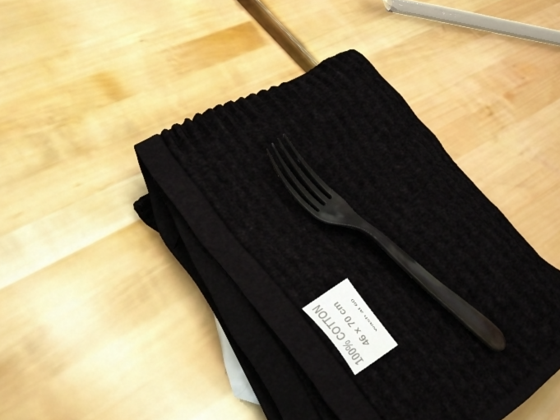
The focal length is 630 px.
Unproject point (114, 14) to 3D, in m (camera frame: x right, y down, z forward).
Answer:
(-0.115, -0.136, 0.429)

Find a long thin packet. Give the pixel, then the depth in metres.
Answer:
[520, 32], 0.550 metres

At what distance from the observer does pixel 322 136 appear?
1.195 feet

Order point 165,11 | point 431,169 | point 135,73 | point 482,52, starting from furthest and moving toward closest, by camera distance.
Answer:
1. point 482,52
2. point 165,11
3. point 135,73
4. point 431,169

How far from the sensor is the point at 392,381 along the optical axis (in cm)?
30.5

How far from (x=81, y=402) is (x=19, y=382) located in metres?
0.03

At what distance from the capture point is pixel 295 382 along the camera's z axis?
0.988ft

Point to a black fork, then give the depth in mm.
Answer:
[474, 320], 331 mm

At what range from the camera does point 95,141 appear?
36.6 centimetres

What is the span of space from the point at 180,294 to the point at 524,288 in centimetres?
18.4

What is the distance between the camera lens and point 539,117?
509 mm

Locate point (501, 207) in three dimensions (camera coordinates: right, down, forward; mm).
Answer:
(150, -2, 442)

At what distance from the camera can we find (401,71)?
1.608 feet

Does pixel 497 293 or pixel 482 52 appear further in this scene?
pixel 482 52

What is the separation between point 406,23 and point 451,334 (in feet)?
0.96

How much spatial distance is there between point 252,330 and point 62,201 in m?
0.13

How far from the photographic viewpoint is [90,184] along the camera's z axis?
0.35 m

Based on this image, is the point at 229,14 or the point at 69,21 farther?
the point at 229,14

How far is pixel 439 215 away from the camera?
14.14 inches
